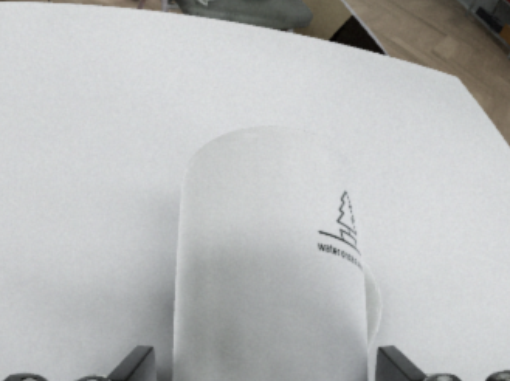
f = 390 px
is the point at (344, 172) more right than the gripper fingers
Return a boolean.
True
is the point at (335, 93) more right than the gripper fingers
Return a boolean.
True
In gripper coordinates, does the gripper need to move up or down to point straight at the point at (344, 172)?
Up.
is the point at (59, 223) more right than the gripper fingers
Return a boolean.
False
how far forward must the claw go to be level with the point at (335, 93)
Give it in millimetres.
About 193 millimetres.
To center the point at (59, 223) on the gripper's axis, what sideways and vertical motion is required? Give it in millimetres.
111 millimetres to the left; 55 millimetres up.
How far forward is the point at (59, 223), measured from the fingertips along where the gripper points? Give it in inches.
About 1.4 inches.
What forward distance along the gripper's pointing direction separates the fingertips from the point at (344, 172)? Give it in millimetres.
About 6 millimetres.
